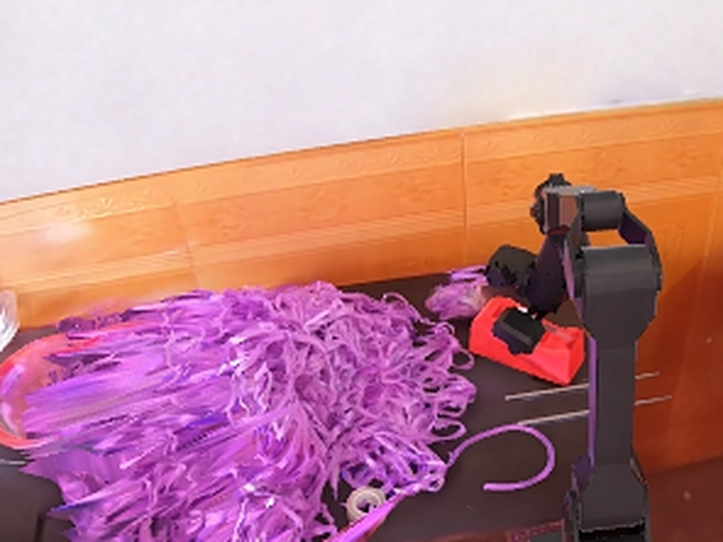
The point at <69, 418> is at a depth of 108.9 centimeters.
The point at <421, 452> lies at roughly 101.9 centimeters from the camera.
From the point at <418, 469> to the point at <89, 518> it is 44.1 centimeters.
From the viewpoint of this photo, the point at <418, 469> is 101.5 centimeters away.
From the lens, the point at <89, 518> is about 99.2 centimeters away.
